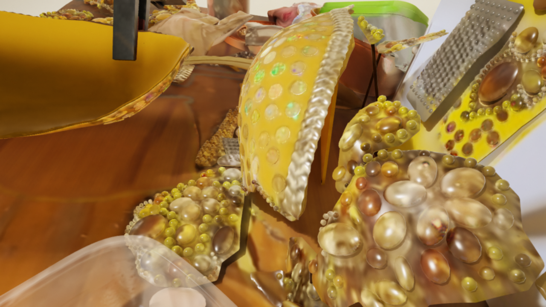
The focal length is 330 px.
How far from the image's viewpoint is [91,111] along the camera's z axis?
11.34 inches

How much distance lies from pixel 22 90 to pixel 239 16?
30.3 centimetres

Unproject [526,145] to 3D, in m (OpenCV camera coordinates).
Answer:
(0.173, -0.006, 0.223)

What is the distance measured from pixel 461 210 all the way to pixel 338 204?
0.06m

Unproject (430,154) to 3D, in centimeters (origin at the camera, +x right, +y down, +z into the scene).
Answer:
(7.8, 0.0, 16.1)

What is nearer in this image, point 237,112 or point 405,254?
point 405,254

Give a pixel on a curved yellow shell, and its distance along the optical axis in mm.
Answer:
(286, 105), 204 mm

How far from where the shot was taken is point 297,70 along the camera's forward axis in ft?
0.69

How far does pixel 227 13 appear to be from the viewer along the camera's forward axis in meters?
0.55

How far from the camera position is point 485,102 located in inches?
9.95

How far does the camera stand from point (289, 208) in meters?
0.18

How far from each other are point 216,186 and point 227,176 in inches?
0.56

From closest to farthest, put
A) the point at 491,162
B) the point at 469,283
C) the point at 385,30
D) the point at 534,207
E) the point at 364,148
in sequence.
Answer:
the point at 469,283, the point at 364,148, the point at 534,207, the point at 491,162, the point at 385,30

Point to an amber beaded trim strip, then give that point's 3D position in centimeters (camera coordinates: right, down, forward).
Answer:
(211, 157), at (-5.8, 0.3, 30.8)

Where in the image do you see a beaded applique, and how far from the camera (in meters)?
(442, 211), 0.141 meters

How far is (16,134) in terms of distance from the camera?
225mm

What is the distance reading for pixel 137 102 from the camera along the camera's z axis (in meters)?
0.25

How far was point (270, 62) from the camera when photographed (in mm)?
227

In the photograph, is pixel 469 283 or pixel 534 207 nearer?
pixel 469 283

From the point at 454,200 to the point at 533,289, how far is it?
12.7cm
